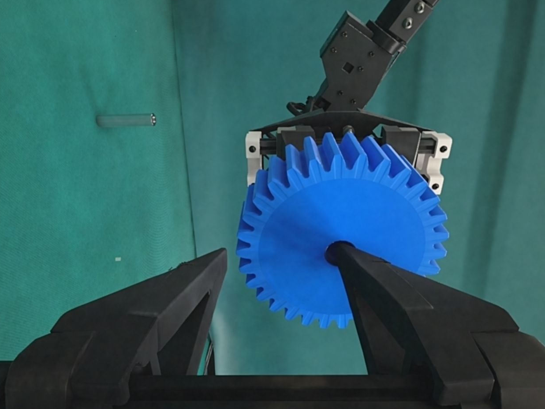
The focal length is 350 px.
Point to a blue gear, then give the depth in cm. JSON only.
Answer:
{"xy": [286, 238], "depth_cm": 16.2}

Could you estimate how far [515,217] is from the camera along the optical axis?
2.215 ft

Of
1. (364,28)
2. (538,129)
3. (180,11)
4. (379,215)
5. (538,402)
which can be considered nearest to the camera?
(538,402)

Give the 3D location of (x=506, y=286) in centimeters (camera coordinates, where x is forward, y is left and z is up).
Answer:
(71.8, -47.0, -16.4)

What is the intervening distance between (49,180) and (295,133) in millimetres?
187

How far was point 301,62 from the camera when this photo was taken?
593 mm

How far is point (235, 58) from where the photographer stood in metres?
0.593

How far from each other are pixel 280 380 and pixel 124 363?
0.117 ft

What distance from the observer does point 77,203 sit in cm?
30.0

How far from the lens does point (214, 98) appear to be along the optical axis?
0.611m

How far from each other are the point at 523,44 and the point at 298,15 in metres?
0.370

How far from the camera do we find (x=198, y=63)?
0.584m

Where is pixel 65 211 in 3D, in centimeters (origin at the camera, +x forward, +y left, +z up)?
(28.4, 16.7, -0.6)

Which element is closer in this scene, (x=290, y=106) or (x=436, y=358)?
(x=436, y=358)

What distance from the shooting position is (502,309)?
88mm

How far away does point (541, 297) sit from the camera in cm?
72.4

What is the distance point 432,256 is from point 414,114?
20.39 inches

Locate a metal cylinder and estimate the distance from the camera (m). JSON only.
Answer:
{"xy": [106, 122], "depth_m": 0.331}

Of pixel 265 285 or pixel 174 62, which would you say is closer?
pixel 265 285
